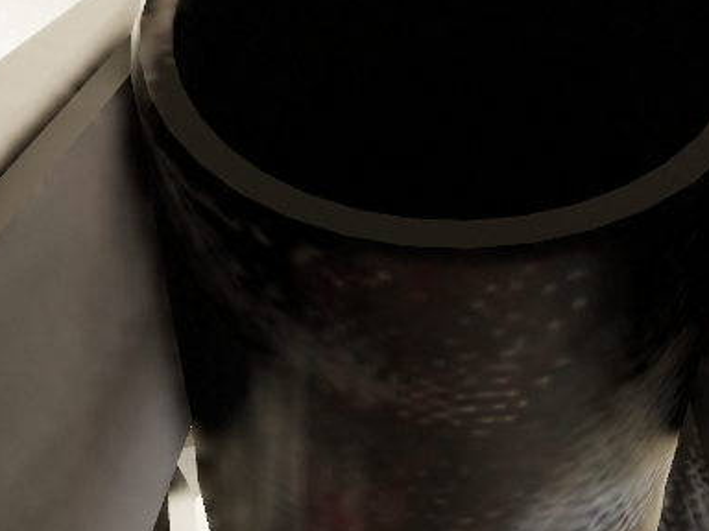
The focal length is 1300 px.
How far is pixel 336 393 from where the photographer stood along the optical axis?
0.239ft

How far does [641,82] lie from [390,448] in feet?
0.099

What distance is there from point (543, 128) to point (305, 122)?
1.8cm

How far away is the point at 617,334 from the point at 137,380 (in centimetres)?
2.8

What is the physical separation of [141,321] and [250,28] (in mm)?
21

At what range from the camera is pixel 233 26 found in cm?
8.4

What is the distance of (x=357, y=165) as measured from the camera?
0.332 ft

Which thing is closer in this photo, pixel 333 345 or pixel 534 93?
pixel 333 345

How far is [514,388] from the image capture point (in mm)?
70

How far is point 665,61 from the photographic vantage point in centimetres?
8.2

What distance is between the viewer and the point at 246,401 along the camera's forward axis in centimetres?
7.9

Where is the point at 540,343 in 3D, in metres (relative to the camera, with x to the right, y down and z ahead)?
(0.010, 0.004, 0.068)

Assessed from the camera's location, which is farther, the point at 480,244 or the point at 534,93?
the point at 534,93

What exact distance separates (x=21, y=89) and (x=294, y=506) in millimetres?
32

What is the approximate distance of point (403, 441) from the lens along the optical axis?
7.4 centimetres

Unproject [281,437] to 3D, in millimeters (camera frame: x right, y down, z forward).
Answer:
(-4, 11, 79)

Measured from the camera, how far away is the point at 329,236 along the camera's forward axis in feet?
0.211

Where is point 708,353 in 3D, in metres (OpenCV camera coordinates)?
(0.024, 0.006, 0.087)

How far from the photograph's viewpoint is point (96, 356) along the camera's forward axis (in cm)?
6.9

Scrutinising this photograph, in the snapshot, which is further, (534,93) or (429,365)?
(534,93)
